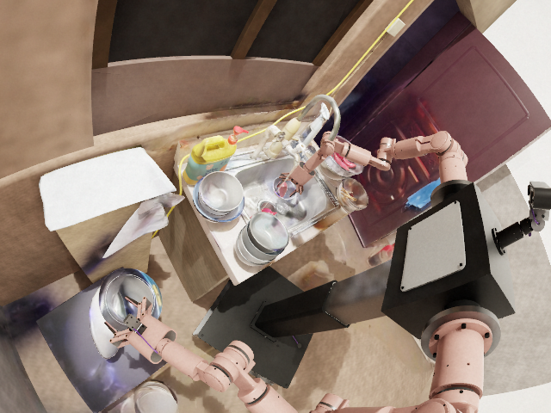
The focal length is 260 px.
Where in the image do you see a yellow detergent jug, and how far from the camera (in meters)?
[206, 154], 0.777 meters

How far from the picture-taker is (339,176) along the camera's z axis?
1.246 metres

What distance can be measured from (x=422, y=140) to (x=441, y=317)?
0.667 m

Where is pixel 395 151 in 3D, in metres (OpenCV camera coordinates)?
(0.466, -0.212, 0.919)

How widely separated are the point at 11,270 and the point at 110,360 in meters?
0.608

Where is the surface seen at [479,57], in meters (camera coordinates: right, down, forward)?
(1.485, -1.089, 1.256)

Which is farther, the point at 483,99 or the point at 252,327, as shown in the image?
the point at 483,99

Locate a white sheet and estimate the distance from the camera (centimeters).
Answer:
(111, 171), 63.8 centimeters

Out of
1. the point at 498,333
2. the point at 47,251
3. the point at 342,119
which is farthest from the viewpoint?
the point at 342,119

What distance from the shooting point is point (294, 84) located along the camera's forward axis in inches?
40.28

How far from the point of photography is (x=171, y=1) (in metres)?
0.418

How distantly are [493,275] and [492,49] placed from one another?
1.891 m

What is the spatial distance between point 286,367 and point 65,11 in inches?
62.84

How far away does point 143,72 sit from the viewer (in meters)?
0.543

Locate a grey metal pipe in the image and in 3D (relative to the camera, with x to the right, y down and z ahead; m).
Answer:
[336, 122], at (0.208, -0.288, 0.844)

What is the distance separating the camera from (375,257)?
2.308 m

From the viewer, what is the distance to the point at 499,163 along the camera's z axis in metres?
1.320

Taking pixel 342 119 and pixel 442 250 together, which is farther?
pixel 342 119

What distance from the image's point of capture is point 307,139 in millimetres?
1266

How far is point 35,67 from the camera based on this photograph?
29.4 cm
